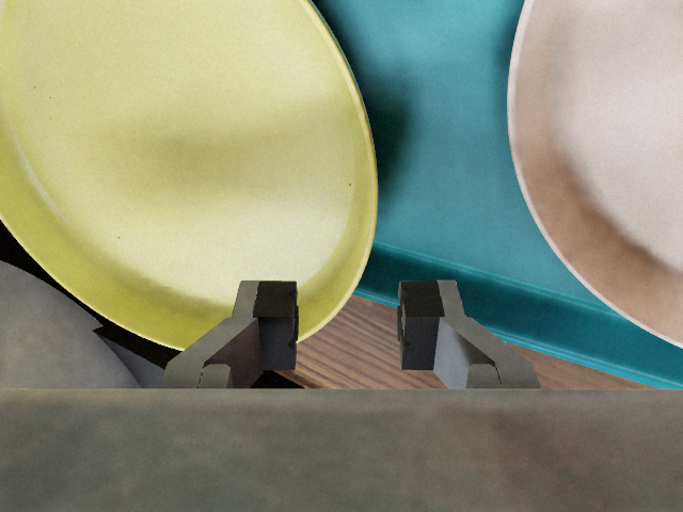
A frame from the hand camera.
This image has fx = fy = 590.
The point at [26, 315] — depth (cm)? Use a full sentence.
The point at [26, 315] is at a depth of 28 centimetres.
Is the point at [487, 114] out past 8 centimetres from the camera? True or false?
True
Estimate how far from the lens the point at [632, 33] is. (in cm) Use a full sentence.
The point at [632, 33] appears at a camera distance of 16 centimetres.
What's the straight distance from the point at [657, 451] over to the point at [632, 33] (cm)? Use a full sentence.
The Euclidean distance from the point at [657, 451] to the point at [632, 33] measures 11 centimetres.
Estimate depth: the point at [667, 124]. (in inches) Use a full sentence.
The estimated depth of the point at [667, 124] from the camera is 7 inches.
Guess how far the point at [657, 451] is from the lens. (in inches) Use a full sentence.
Looking through the camera, the point at [657, 451] is about 4 inches away.
